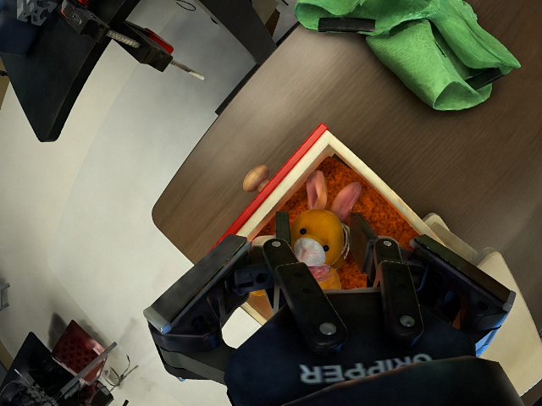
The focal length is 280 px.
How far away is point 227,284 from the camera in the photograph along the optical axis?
0.399 feet

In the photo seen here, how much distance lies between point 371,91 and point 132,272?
1.313 meters

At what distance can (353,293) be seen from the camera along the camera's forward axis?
0.314 ft

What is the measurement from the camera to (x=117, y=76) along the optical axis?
39.74 inches

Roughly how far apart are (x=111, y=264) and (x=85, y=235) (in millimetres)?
223

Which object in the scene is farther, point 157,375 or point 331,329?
point 157,375

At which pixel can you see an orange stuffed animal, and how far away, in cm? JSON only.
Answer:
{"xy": [312, 238], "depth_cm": 15.2}

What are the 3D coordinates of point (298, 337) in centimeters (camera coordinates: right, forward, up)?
(0.8, 7.6, -4.1)

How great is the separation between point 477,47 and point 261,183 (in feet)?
0.692

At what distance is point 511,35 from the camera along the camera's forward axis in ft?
0.527

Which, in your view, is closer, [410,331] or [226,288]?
[410,331]

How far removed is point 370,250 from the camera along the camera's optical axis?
0.132 meters

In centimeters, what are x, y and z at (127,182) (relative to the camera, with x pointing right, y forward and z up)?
(-62.7, 109.5, 9.1)

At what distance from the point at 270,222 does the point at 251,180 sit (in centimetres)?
3.3

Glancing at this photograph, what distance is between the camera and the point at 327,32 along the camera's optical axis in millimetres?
204

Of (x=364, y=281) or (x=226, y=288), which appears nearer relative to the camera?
(x=226, y=288)

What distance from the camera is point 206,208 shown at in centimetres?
25.9

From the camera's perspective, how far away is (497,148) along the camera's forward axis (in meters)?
0.190
